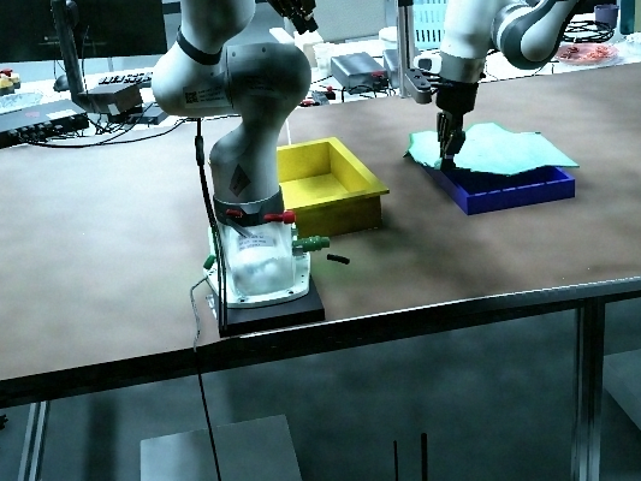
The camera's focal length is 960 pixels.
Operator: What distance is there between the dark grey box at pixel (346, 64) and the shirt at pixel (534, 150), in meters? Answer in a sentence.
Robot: The distance is about 0.93 m.
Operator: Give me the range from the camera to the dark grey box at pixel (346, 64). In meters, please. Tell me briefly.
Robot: 2.81 m.
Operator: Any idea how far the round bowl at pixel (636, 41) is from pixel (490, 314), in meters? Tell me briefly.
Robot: Roughly 1.64 m in a straight line.
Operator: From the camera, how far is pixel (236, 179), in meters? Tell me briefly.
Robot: Somewhere near 1.56 m.
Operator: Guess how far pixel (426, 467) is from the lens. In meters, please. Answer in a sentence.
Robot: That's 1.67 m.
